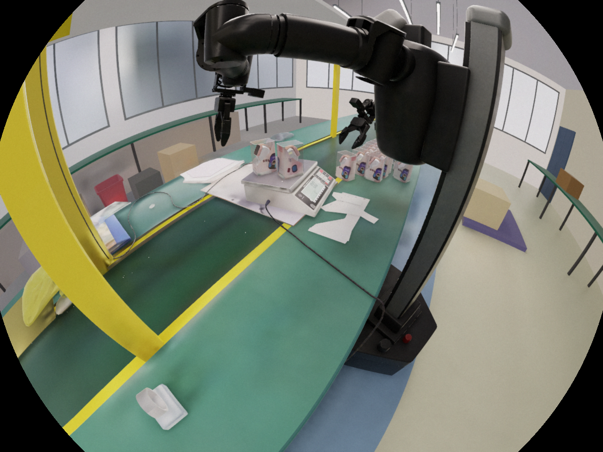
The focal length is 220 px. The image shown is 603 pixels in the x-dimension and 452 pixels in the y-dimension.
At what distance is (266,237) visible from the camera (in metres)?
0.730

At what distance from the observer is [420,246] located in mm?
613

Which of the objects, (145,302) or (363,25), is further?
(145,302)

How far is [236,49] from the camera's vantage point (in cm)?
24.7

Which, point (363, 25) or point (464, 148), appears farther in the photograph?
point (464, 148)

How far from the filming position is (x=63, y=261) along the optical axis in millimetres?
170

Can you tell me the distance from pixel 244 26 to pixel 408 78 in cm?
37.1

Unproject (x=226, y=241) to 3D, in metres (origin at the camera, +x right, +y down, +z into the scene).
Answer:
(-0.258, 0.053, 0.711)

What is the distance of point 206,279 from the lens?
0.575 meters

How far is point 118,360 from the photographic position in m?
0.332

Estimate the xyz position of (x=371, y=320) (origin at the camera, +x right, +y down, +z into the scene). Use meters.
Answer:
(0.323, 0.438, 0.894)

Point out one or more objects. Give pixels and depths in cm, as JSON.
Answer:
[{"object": "yellow post", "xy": [101, 310], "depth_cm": 23.9}, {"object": "white cutout", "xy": [333, 206], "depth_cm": 85.2}, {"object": "digital scale", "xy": [319, 184], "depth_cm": 88.6}]

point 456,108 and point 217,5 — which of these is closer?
point 217,5

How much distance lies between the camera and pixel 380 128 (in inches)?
20.48

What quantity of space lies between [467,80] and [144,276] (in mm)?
1046

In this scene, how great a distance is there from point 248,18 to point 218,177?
36.61 inches

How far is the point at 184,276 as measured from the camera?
0.579m

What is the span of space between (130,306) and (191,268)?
0.239 metres
